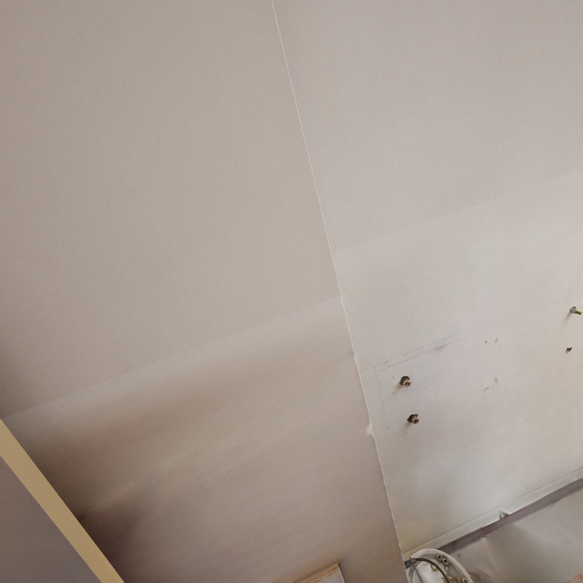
**Question:** Guess how far pixel (409, 217) is from the lens.
**Answer:** about 0.581 m

**Question:** From this vantage point, how far off is pixel (364, 154)?
**Answer:** about 0.524 m

**Question:** distance from camera to pixel (221, 61)?
**Answer:** about 0.270 m

**Question:** Depth-wise, which is further back, pixel (109, 198) or pixel (375, 124)?
**Answer:** pixel (375, 124)

**Question:** How far off is pixel (224, 173) from whoever took this picture?
**Answer:** about 0.300 m

**Question:** I'm wondering how far pixel (109, 198) is from pixel (375, 124).
**Answer:** about 0.456 m

**Question:** What's the distance to pixel (191, 62) from the camera position?
**Answer:** about 0.265 m

**Question:** how far between pixel (221, 61) and pixel (409, 217)
**Answer:** about 0.444 m

